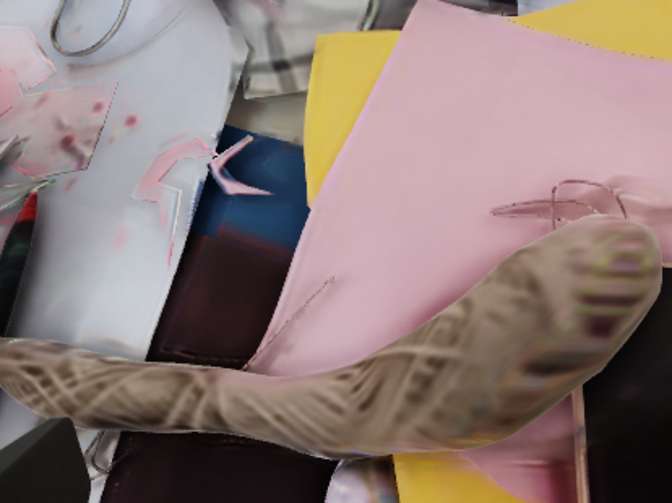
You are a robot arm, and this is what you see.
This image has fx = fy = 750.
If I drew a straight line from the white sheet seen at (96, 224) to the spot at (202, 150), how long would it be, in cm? about 5.8 cm
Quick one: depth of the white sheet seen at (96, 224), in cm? about 34.4 cm
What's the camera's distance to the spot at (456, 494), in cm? about 26.4 cm
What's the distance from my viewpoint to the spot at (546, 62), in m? about 0.362 m
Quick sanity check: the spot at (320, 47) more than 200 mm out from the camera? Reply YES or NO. YES
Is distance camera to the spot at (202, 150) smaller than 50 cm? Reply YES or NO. YES
